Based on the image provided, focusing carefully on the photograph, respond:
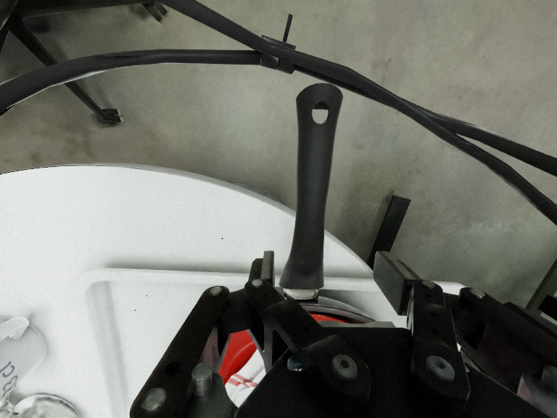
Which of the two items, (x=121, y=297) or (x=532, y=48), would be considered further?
(x=532, y=48)

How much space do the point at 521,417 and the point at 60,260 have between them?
387mm

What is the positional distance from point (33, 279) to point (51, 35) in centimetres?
99.7

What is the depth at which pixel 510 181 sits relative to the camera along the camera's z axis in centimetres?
8.6

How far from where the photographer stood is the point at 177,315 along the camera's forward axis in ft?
0.985

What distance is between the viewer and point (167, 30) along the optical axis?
823mm

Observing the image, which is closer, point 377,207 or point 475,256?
point 377,207

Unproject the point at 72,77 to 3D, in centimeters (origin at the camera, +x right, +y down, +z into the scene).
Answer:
(-5.5, -3.5, 6.4)

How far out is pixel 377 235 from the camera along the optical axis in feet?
3.321

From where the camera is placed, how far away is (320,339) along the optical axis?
7.6 centimetres

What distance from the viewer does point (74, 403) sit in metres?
0.345

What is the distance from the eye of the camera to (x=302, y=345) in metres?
0.074

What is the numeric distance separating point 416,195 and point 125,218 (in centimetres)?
105.8

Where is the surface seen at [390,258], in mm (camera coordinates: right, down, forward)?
(68, 30, 144)

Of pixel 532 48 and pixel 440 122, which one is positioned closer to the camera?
pixel 440 122

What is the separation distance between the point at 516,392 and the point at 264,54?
0.491 feet

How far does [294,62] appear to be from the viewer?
8.6 cm

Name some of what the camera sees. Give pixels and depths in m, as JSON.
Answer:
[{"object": "black frying pan", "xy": [319, 149], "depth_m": 0.159}]
